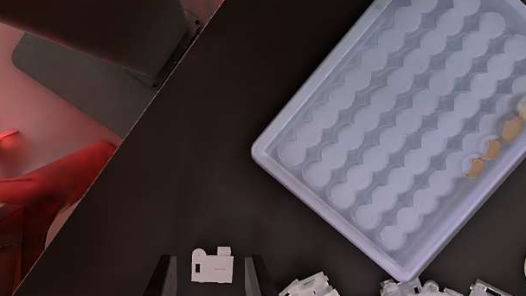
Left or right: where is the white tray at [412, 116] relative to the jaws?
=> Right
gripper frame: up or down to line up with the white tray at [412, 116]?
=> Up
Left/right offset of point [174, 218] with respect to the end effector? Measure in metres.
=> Left 0.018 metres
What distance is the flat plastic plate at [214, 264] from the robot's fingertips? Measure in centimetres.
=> 1.3 centimetres
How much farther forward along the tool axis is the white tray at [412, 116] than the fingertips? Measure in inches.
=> 0.3 inches
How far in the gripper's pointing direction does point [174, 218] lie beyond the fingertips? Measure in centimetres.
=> 1.6 centimetres
